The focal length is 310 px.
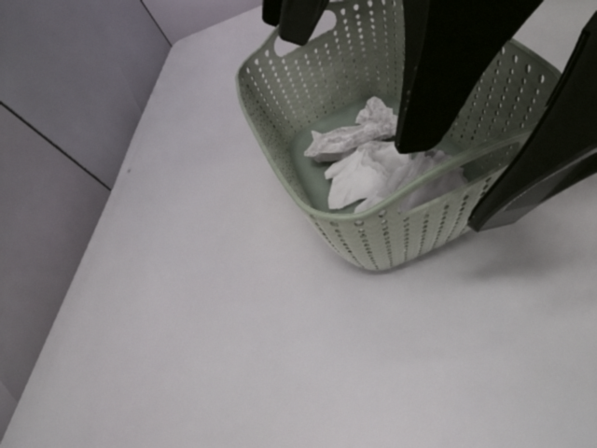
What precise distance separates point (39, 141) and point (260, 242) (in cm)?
26.6

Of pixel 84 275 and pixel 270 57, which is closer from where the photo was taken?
pixel 270 57

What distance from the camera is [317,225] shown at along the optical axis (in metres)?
0.164

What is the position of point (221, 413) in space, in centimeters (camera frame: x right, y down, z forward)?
(-5.1, 12.6, 20.5)

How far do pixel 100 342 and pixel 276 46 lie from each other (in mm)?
450

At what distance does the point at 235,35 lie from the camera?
549 mm

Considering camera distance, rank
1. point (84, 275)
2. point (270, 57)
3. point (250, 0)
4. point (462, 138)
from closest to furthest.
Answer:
point (462, 138), point (270, 57), point (84, 275), point (250, 0)

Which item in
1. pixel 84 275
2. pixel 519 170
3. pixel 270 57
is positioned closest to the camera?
pixel 519 170

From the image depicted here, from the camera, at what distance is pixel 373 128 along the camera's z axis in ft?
0.894

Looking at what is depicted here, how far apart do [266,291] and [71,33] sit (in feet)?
1.426

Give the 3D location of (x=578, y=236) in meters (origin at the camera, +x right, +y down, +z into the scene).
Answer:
(0.175, 0.008, 0.193)

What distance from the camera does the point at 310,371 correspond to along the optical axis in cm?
20.1

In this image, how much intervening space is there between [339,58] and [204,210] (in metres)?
0.200

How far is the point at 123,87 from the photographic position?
0.474 metres

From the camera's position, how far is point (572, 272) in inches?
7.23

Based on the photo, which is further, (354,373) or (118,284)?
(118,284)

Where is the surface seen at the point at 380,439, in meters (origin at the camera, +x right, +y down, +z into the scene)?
(0.045, 0.118, 0.170)

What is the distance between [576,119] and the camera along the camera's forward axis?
0.074m

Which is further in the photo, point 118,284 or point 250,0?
point 250,0

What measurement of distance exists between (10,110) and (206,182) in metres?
0.198

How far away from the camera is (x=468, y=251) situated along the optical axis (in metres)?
0.210

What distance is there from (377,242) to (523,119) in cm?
11.5

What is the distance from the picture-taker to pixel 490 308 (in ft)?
0.614
